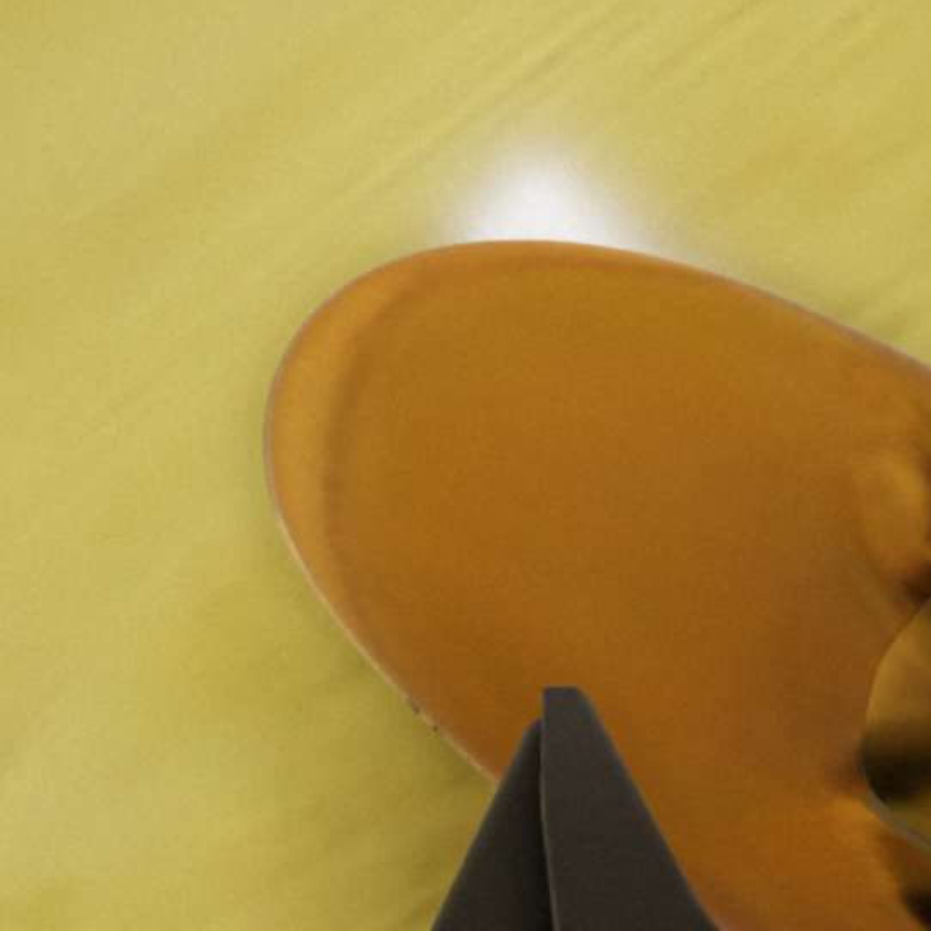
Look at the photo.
how about the spot at x=370, y=30, up or down from the tool axis in the gripper cam?
up
Relative to where the hand is now, is the spot at x=296, y=502 left or right?
left
On which side, left or right, of the fingers is the spot at x=370, y=30?
left
How far is the spot at x=296, y=502 beyond where the jaws currently end, along the gripper axis?
0.083 m
By how much should the gripper move forward to bring its tips level with the spot at x=370, y=30?
0.164 m
